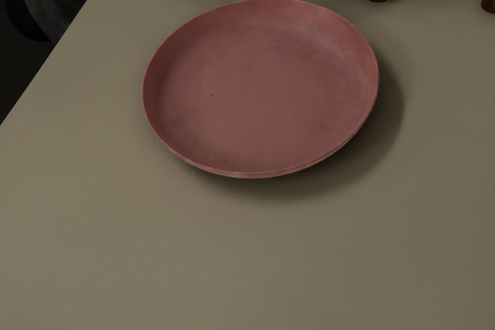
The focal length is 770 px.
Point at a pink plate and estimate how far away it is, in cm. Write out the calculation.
Location: (300, 55)
Opposite edges: (141, 87), (378, 87)
Apparent size = 378 - 141 = 237 px
Actual size: about 19.2 cm
Depth = focal length * actual size / apparent size = 770 * 19.2 / 237 = 62.4 cm
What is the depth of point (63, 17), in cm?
92.7
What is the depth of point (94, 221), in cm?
59.0
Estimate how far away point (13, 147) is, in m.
0.649
